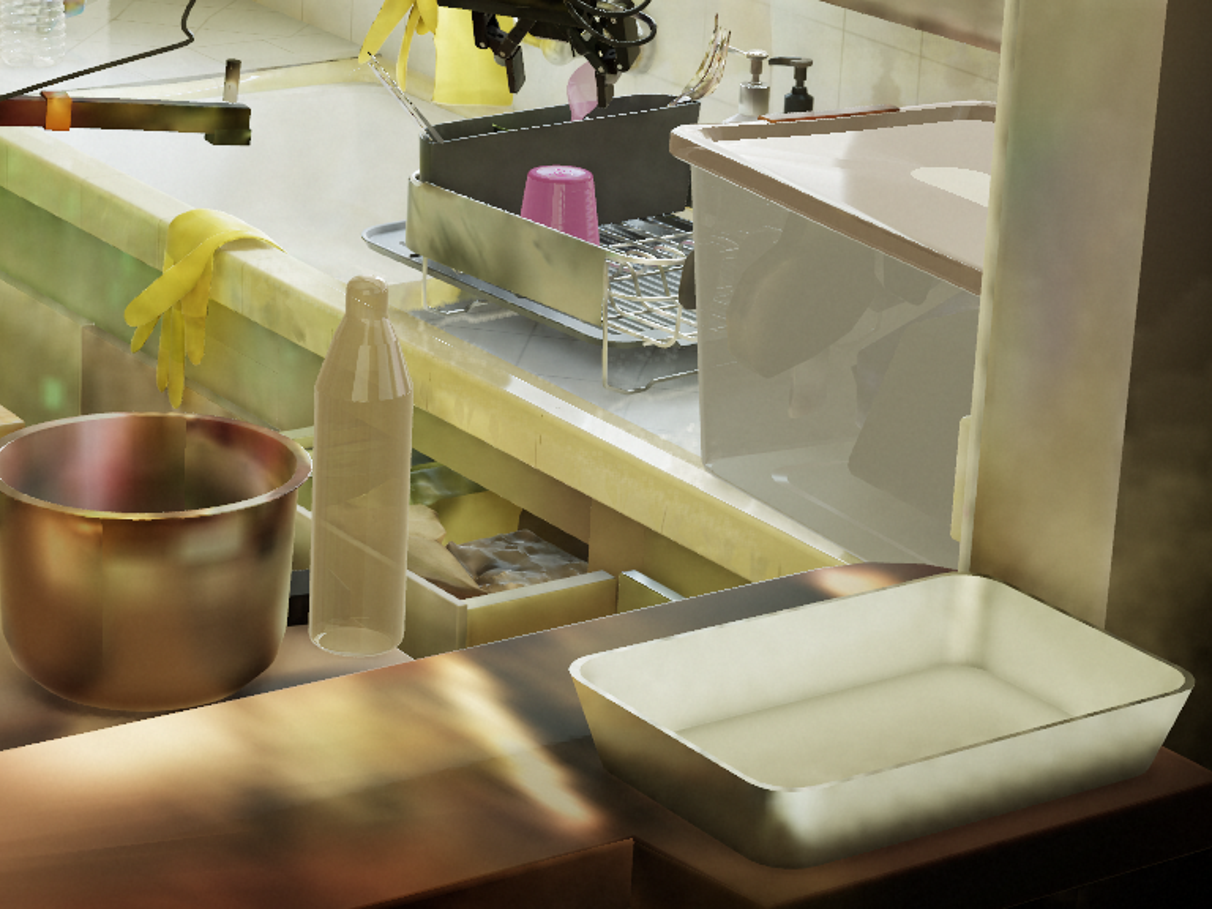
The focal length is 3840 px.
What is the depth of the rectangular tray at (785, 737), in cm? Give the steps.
True span ≈ 31.4 cm
Edge pixels: (621, 779), (1156, 655)
Apparent span = √((1156 − 621)² + (779 − 655)²) = 549 px
Depth = focal length × true span ÷ apparent span = 3840 × 31.4 ÷ 549 = 219.6 cm
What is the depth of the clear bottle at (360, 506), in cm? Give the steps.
True span ≈ 26.1 cm
Edge pixels: (357, 656), (366, 274)
Apparent span = √((366 − 357)² + (656 − 274)²) = 382 px
Depth = focal length × true span ÷ apparent span = 3840 × 26.1 ÷ 382 = 262.4 cm
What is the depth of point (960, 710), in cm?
215.6
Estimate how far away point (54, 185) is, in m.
3.755
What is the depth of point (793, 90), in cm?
359.2
